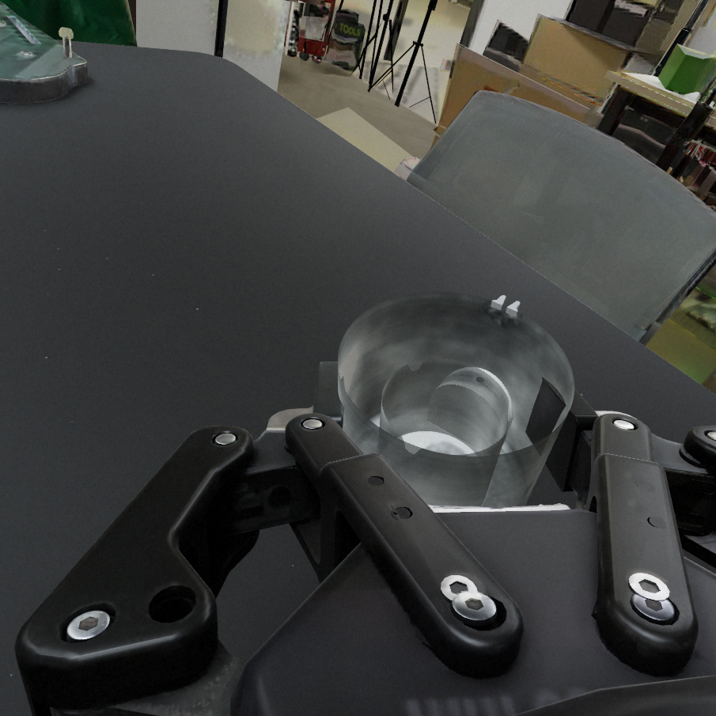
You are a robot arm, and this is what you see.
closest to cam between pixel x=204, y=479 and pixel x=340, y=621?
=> pixel x=340, y=621
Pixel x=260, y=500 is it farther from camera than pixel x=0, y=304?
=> no
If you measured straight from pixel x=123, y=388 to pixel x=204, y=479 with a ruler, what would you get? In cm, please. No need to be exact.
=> approx. 22 centimetres
